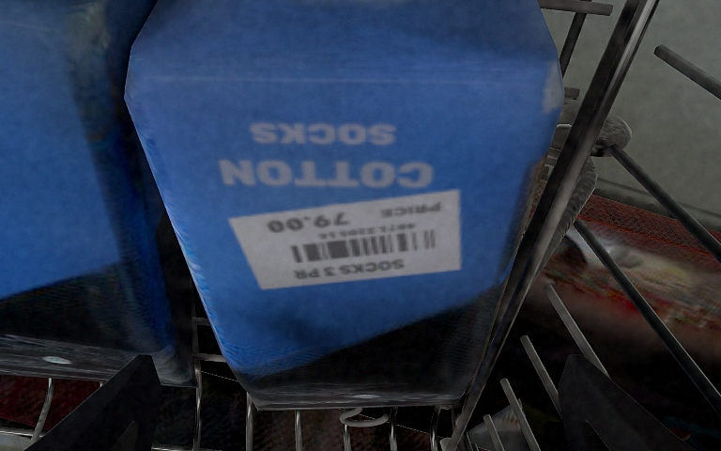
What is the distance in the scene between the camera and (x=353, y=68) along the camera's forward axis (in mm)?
106

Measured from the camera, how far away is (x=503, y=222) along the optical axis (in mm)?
131

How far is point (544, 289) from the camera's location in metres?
0.182

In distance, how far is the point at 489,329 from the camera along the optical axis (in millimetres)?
171

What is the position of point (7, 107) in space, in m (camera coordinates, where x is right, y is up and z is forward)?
(-0.072, 0.024, 0.112)

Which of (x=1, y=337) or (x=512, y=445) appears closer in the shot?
(x=1, y=337)

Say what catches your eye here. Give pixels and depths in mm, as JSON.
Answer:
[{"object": "wire shopping cart", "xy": [590, 123], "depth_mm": 143}]

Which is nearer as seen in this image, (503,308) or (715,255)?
(715,255)

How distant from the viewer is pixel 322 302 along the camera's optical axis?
15.8 cm

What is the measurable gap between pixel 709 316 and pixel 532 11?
63.3 centimetres

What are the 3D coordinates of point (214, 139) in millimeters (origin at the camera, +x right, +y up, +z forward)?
(-30, 18, 115)

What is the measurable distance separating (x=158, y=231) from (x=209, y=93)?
0.204ft

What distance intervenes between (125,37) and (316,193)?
0.169ft

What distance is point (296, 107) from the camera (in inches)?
4.29

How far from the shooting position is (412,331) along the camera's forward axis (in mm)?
168

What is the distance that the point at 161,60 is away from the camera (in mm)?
108

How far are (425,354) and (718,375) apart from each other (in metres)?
0.645

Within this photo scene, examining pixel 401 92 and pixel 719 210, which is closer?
pixel 401 92
